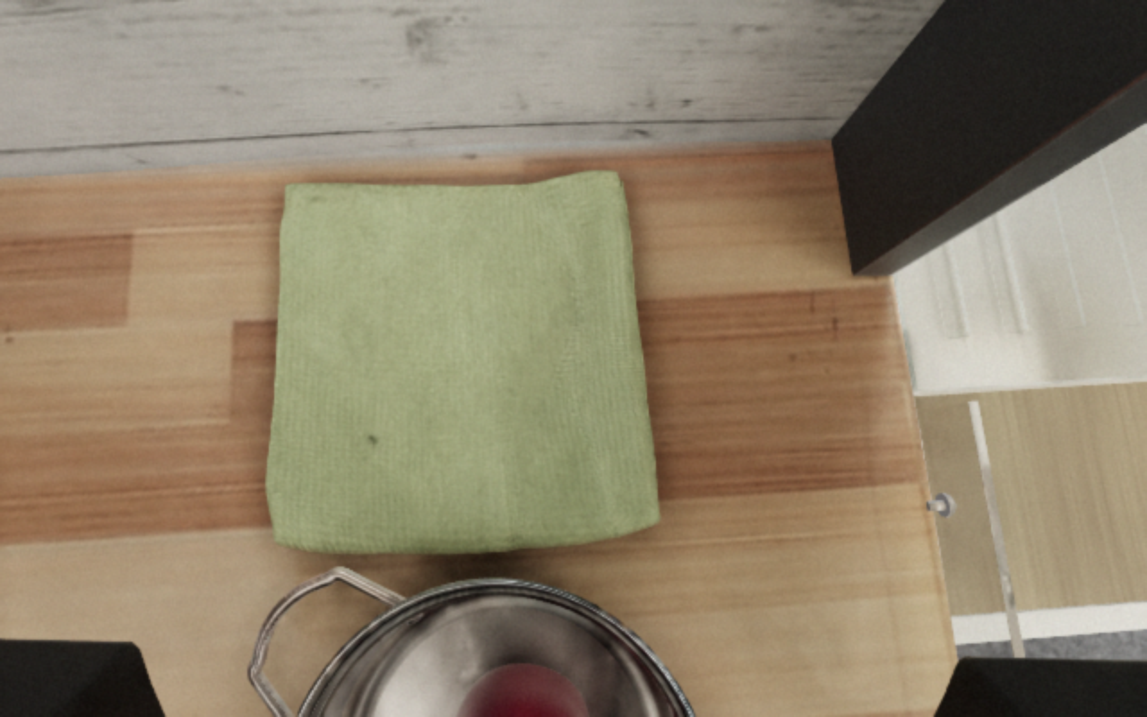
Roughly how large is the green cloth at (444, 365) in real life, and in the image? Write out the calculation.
Physical size ≈ 10.4 cm
Edge pixels: (276, 373), (643, 357)
Size in the image = √((643 - 276)² + (373 - 357)²) = 367 px
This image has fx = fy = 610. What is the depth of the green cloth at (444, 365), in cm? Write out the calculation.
Depth = focal length × physical size / size in the image = 610 × 10.4 / 367 = 17.3 cm
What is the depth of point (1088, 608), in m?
0.290
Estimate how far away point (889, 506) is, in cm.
18.0
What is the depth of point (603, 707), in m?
0.165
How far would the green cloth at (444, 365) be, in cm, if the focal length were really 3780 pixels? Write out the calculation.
Depth = focal length × physical size / size in the image = 3780 × 10.4 / 367 = 107.1 cm
